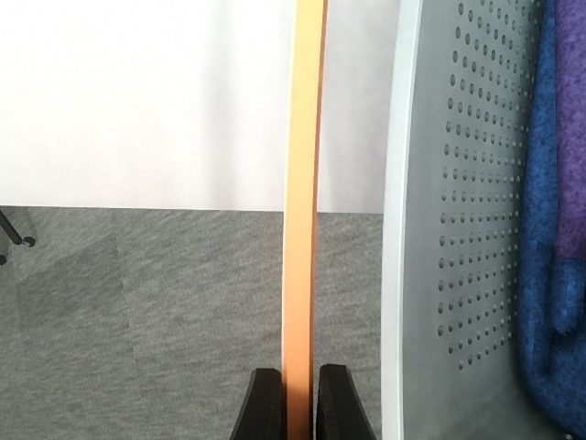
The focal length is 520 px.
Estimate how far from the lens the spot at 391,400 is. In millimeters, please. approximately 217 mm
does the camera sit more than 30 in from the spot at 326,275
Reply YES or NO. YES
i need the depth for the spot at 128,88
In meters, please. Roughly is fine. approximately 0.20 m
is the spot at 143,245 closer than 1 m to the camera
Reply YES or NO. NO
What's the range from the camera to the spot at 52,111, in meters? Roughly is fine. approximately 0.17 m
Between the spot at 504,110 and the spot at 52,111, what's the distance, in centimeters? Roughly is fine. approximately 22 cm
